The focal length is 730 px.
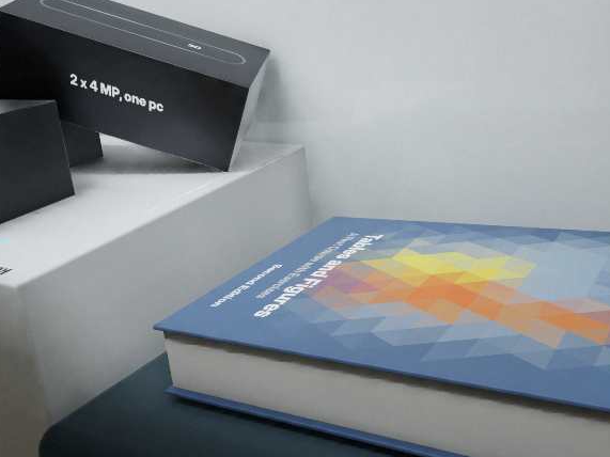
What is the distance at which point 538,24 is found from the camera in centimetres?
50.3

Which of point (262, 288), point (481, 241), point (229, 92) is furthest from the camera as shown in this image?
point (229, 92)

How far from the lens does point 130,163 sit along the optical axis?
2.146 ft

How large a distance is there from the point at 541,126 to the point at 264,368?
0.933 ft

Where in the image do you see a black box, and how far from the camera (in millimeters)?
(96, 36), 552 millimeters

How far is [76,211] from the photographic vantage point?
528 mm

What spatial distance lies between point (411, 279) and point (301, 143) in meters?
0.268

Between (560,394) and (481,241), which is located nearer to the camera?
(560,394)

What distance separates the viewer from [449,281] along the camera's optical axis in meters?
0.408

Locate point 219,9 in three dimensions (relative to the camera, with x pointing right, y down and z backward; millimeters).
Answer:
(-77, -199, -659)

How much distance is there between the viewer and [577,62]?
0.497 meters

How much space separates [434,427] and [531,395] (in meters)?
0.052

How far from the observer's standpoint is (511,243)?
454mm

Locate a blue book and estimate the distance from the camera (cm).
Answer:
(566, 320), 34.6 cm

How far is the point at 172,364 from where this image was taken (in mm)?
403

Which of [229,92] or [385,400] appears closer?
[385,400]

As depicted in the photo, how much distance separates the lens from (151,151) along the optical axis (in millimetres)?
696

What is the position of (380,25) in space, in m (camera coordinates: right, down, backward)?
(0.059, -0.159, -0.572)

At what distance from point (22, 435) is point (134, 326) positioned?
0.095 meters
